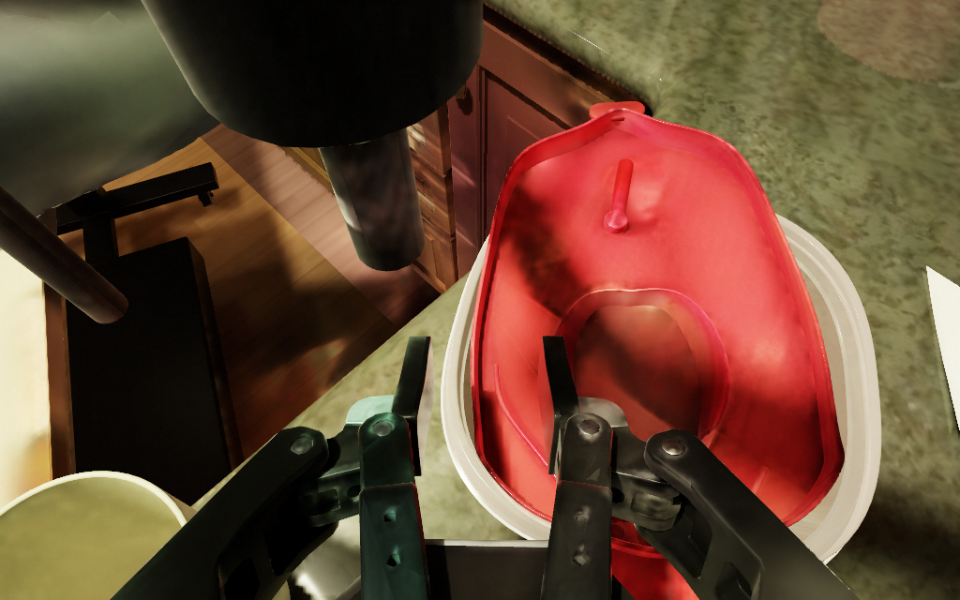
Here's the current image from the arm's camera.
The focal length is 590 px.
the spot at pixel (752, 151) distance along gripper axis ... 0.245m
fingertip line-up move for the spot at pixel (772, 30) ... 0.228m right, 0.059m up
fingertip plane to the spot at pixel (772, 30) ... 0.352m
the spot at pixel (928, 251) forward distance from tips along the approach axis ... 0.173m
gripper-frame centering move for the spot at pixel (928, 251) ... 0.272m right, 0.046m down
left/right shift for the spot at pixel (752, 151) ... 0.184m right
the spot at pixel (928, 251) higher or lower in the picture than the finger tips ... higher
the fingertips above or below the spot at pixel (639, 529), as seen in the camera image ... above
